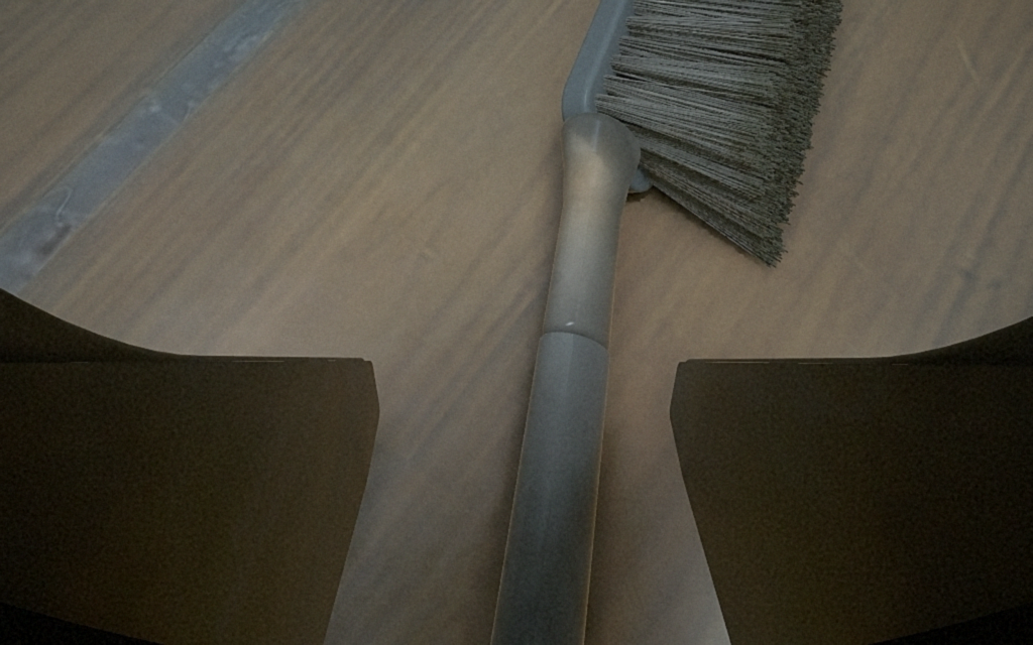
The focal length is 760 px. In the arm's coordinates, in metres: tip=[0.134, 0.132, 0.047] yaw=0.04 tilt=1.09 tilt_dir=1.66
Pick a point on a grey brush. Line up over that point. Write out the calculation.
Grey brush: at (661, 70)
Where the gripper would land: (535, 423)
Error right in the picture ≈ 0.029 m
Error up in the picture ≈ 0.081 m
Picture right, in the arm's axes = (cos(yaw), sin(yaw)) = (cos(0.04), sin(0.04)) = (0.999, 0.040)
Picture up, in the arm's axes = (-sin(yaw), cos(yaw)) = (-0.040, 0.999)
Move = error right × picture right + error up × picture up = 0.029 × (0.999, 0.040) + 0.081 × (-0.040, 0.999) = (0.026, 0.082) m
Goal = tip + move = (0.134, 0.132) + (0.026, 0.082) = (0.160, 0.214) m
Distance to move = √(0.026² + 0.082²) = 0.086 m
Already lined up (within 0.02 m)? 0.086 ≥ 0.02, so no
